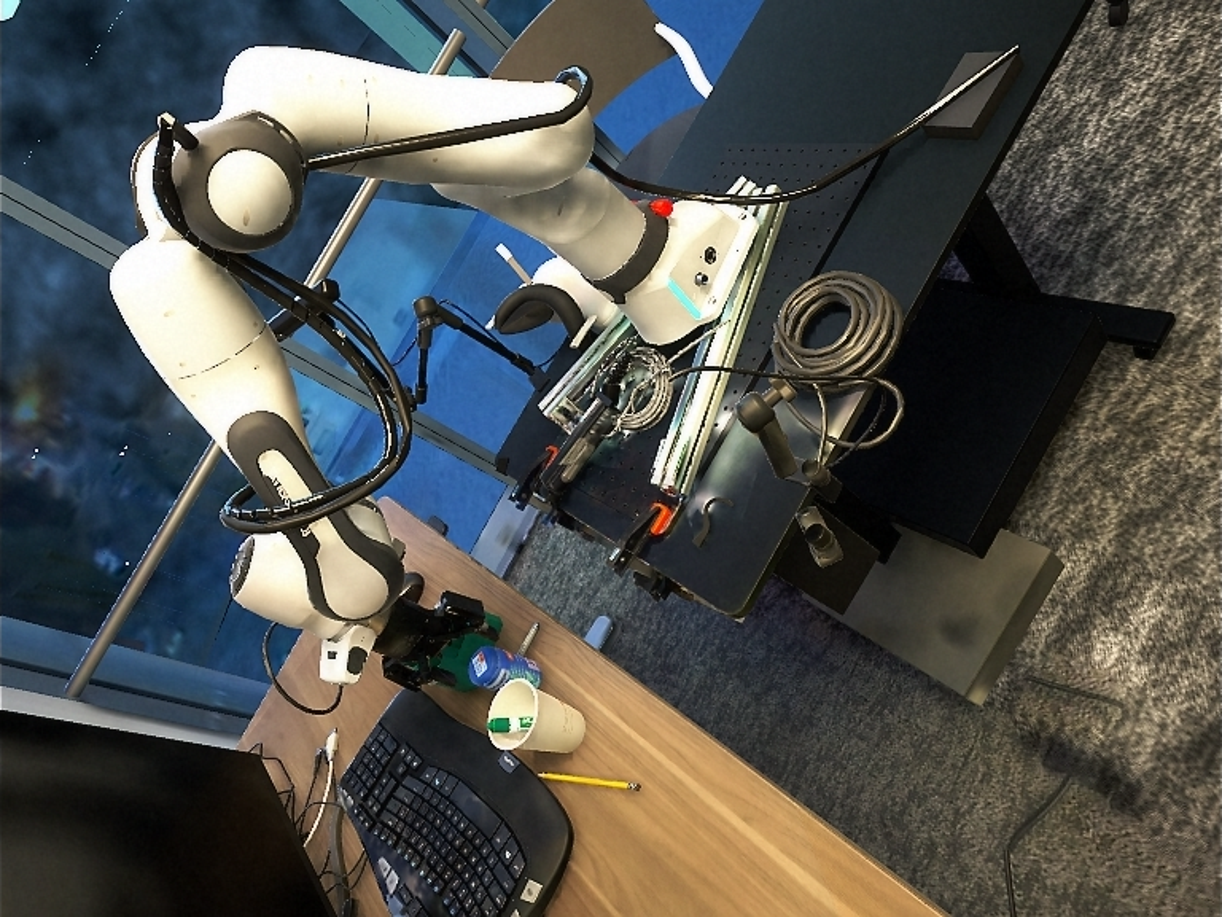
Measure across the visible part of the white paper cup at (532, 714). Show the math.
Physical size ≈ 12.5 cm
Edges: (490, 712), (583, 717)
Size in the image = √((583 - 490)² + (717 - 712)²) = 93 px
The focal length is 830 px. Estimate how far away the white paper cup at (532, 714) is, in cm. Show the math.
Depth = focal length × physical size / size in the image = 830 × 12.5 / 93 = 111.6 cm
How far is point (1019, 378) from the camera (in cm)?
153.9
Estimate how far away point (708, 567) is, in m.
1.031
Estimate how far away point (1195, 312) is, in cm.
154.9
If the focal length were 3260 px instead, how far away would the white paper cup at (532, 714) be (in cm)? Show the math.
Depth = focal length × physical size / size in the image = 3260 × 12.5 / 93 = 438.2 cm
